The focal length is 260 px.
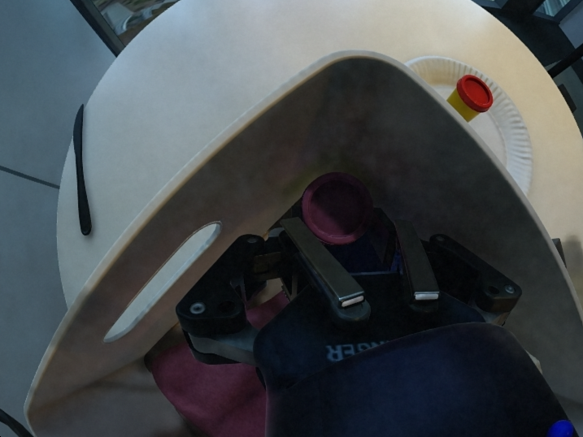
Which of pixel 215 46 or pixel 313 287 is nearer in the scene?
pixel 313 287

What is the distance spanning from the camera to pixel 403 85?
0.276 ft

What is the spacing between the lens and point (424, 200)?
0.441 ft

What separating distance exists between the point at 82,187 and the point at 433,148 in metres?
0.34

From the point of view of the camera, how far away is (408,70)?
7.9cm

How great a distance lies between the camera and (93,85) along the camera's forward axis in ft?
2.49

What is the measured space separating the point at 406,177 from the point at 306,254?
79mm

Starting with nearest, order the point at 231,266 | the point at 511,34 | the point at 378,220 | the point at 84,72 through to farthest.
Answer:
the point at 231,266, the point at 378,220, the point at 511,34, the point at 84,72

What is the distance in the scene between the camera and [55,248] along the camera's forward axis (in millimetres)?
420

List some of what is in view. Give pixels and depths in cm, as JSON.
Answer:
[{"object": "black plastic table knife", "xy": [77, 130], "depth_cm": 24.4}, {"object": "pink tub lid", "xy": [341, 196], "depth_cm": 16.5}]

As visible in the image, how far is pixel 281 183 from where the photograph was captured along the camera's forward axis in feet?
0.49

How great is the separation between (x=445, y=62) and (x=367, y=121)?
24.3 centimetres

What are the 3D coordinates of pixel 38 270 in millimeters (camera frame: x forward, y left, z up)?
(345, 535, -111)

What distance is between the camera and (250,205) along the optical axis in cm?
13.7

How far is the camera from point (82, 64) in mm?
677

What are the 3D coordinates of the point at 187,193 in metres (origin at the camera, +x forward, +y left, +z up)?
(0.080, 0.034, 0.008)

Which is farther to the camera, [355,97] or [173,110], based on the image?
[173,110]

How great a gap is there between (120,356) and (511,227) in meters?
0.26
